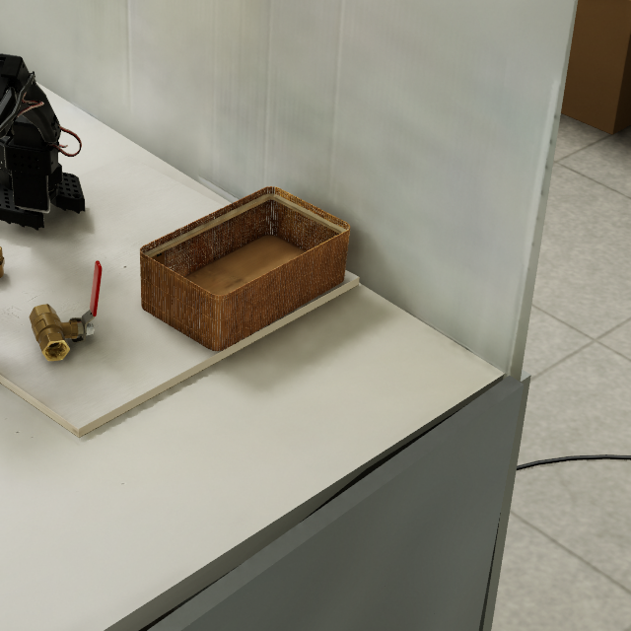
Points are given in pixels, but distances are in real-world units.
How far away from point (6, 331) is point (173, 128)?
0.40 metres

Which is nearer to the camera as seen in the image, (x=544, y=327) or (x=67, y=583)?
(x=67, y=583)

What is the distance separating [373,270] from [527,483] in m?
1.02

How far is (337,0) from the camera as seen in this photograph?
1.50 meters

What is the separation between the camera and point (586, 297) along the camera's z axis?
3017mm

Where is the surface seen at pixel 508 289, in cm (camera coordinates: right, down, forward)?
(18.9, -2.6, 147.3)

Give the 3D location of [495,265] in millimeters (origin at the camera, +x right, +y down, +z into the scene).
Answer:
(176, -49, 1474)

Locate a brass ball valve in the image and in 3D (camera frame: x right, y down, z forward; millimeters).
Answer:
(47,335), at (-262, 20, 1474)

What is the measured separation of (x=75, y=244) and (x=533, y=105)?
56.6 cm

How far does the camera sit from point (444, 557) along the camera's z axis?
1.55 metres

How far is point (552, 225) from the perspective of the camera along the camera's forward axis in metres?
3.24

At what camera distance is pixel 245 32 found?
1.64 m

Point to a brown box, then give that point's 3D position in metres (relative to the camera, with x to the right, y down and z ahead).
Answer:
[276,242], at (-0.043, -0.082, 1.674)

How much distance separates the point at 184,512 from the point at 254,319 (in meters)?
0.27

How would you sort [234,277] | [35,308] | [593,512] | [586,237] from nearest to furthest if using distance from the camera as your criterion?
1. [35,308]
2. [234,277]
3. [593,512]
4. [586,237]

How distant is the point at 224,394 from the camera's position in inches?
57.93

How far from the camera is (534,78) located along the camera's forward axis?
1.35 metres

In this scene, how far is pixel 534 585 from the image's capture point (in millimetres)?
2344

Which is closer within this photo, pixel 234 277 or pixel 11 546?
pixel 11 546
